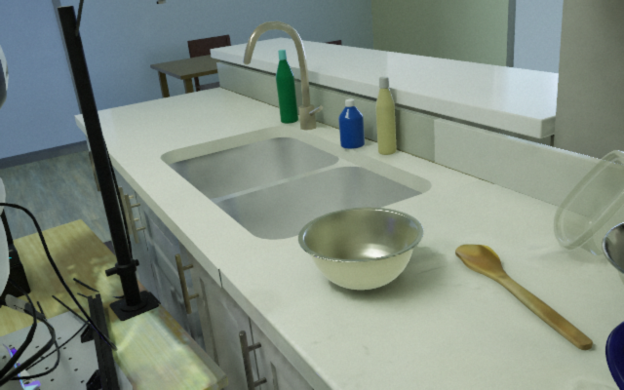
the bowl at pixel x=333, y=240 physical width = 16.9 cm.
measured distance the bowl at pixel x=333, y=240 to the wooden spoon at pixel x=487, y=263 = 25.7 cm.
